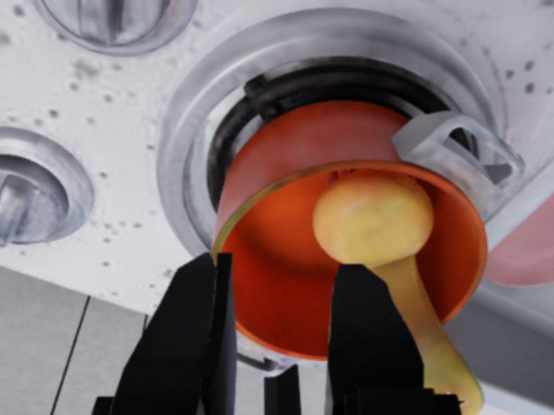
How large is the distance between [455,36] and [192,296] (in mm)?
132

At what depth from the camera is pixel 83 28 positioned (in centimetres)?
16.1

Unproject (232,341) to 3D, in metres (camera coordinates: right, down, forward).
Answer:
(-0.010, 0.030, 0.121)

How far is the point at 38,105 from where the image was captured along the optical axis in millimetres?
198

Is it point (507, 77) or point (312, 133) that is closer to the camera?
point (312, 133)

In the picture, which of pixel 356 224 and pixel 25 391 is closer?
pixel 356 224

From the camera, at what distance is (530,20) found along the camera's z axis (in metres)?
0.183

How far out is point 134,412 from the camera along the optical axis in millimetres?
92

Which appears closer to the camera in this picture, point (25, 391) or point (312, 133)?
point (312, 133)

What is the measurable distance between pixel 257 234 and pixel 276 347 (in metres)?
0.044

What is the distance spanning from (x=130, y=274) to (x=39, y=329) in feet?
3.464

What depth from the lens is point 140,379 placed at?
0.317 ft

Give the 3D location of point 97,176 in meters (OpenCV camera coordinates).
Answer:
(-0.070, -0.012, 0.218)

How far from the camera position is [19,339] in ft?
3.947

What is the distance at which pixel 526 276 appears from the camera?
0.346 meters

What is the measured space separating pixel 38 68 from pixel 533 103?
17.8 cm

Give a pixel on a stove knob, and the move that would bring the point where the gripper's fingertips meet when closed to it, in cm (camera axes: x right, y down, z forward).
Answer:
[16, 212], offset (-9.5, -1.6, 7.1)

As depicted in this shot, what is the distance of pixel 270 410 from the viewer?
68.1cm
